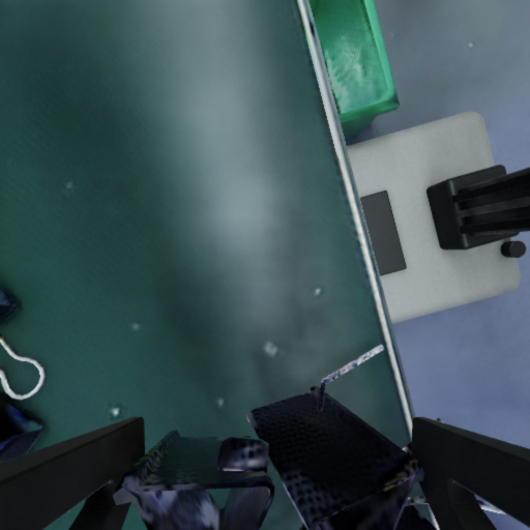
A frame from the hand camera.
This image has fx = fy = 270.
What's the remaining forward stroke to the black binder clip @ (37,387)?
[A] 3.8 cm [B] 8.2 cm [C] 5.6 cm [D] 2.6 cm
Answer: C
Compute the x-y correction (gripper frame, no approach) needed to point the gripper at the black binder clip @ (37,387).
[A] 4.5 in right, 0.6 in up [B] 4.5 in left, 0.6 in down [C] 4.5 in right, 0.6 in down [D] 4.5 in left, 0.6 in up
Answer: B
